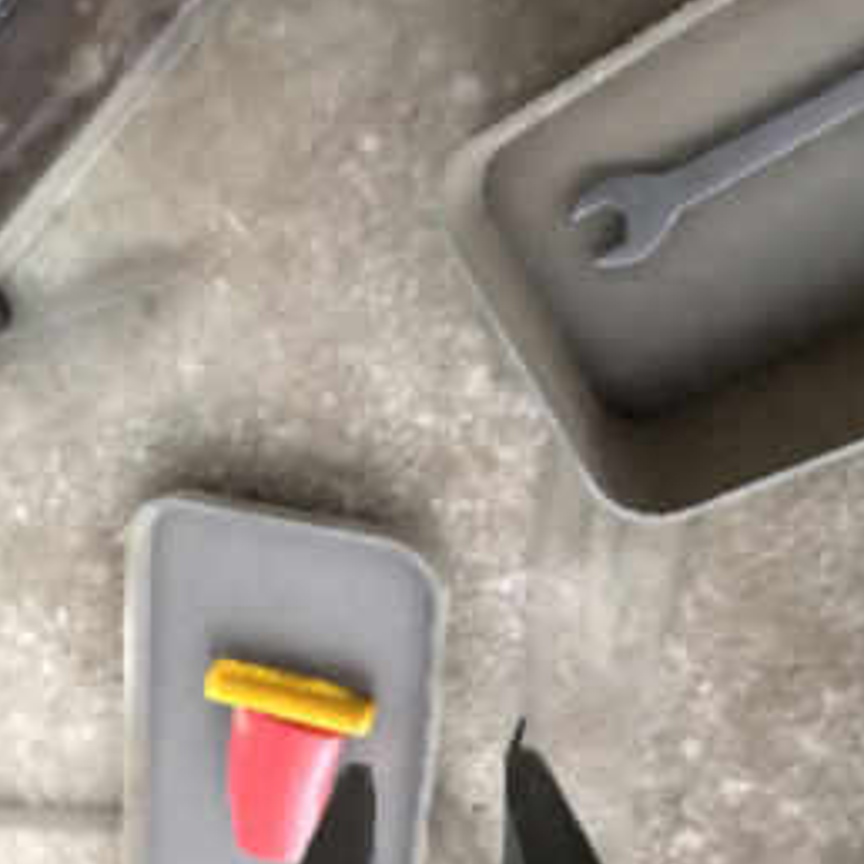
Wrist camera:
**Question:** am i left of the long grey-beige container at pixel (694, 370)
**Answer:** Yes

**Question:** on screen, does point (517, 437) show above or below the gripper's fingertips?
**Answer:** Point (517, 437) appears above the gripper's fingertips in the photo.

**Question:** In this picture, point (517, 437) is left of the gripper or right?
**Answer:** I'd say right.

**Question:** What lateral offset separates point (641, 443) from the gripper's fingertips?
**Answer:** Close to 1.8 in to the right.

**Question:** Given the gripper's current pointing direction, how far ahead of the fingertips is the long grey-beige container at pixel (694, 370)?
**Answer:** About 3.3 in.

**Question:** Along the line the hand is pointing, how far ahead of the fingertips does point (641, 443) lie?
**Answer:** Point (641, 443) is 2.9 in ahead.

